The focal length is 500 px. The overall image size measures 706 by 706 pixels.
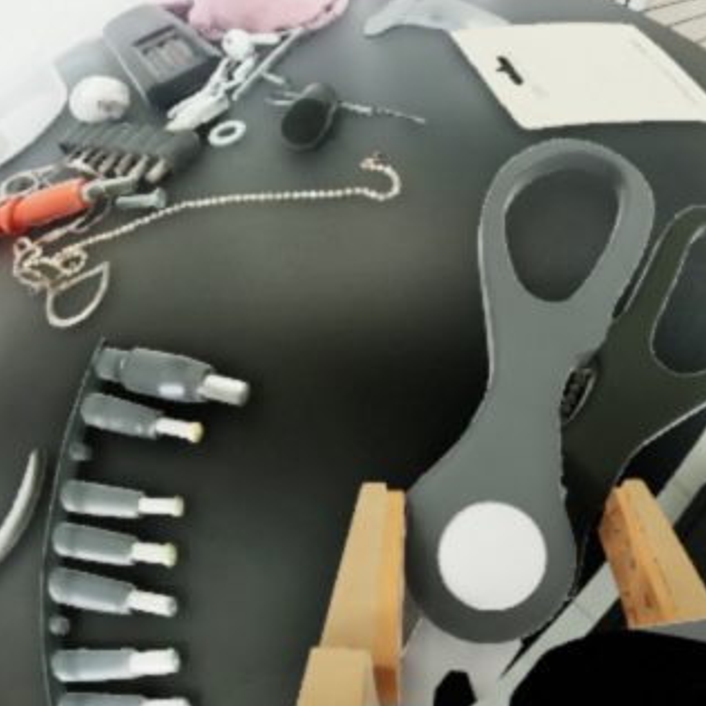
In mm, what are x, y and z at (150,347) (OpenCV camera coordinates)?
(-66, -3, 156)

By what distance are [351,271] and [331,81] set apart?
119 mm

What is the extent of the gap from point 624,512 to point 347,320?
3.86 inches

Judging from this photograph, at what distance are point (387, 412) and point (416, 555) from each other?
5.9 centimetres

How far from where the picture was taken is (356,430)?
13.4 cm

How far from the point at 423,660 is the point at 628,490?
4.7 cm

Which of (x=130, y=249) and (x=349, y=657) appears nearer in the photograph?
(x=349, y=657)

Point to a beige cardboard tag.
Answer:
(555,56)

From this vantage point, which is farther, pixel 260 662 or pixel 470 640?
pixel 260 662

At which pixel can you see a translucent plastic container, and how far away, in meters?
(16,110), 0.217 meters

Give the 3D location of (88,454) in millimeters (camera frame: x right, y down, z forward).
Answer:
(-81, 28, 134)

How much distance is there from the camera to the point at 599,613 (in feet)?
2.36

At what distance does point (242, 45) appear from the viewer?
226mm

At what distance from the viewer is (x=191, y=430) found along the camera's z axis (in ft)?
0.43

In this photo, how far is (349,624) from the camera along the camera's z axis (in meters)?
0.06

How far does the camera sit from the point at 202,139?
0.20 metres

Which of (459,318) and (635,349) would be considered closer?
(635,349)

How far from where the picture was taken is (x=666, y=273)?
0.10 metres

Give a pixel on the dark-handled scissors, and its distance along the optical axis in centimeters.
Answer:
(519, 573), 7.4 centimeters

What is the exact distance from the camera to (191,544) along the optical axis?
0.408 ft
